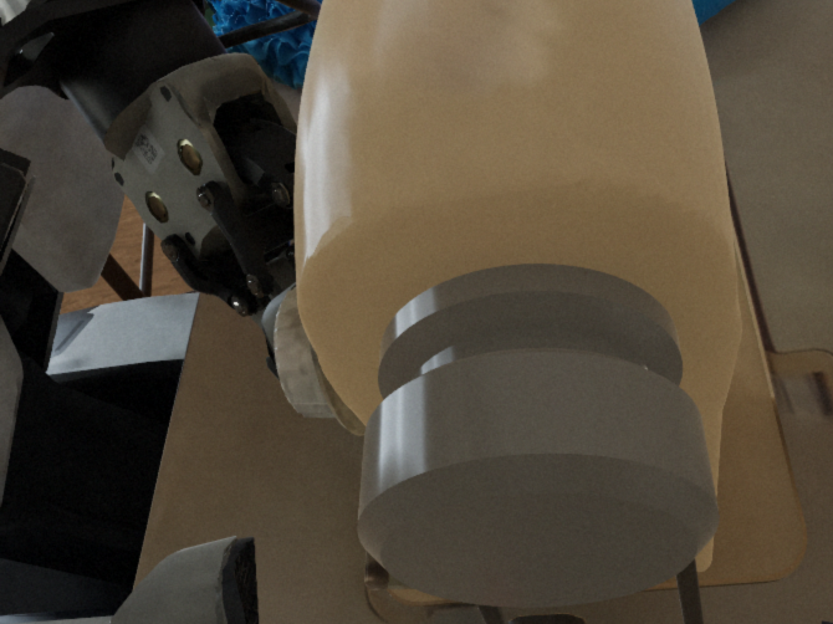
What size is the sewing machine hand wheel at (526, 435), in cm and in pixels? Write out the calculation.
Physical size ≈ 6.7 cm
Endpoints: (364, 435), (704, 435)
Size in pixels = 704 − 364 = 340 px
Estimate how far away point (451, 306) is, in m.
0.166
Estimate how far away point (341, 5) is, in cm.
19.6
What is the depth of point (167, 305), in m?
1.091
